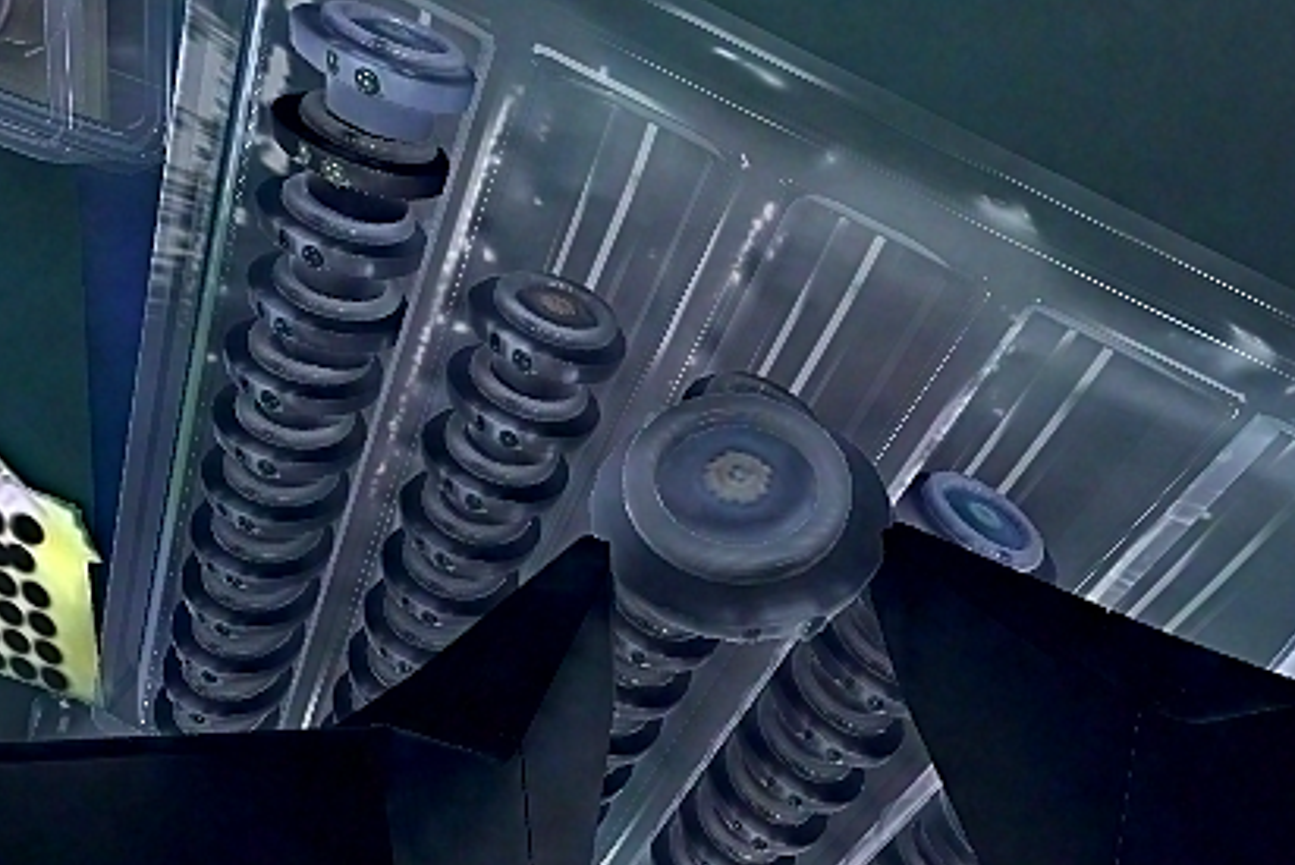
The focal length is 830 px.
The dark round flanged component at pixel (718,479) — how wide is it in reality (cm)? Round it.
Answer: 4 cm.
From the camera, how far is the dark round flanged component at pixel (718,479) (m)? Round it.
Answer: 0.11 m.
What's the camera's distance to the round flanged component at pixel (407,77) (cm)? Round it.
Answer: 16 cm.
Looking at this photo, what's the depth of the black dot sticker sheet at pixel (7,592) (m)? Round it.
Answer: 0.31 m.
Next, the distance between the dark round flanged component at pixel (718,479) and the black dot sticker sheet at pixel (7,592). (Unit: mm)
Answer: 327 mm.
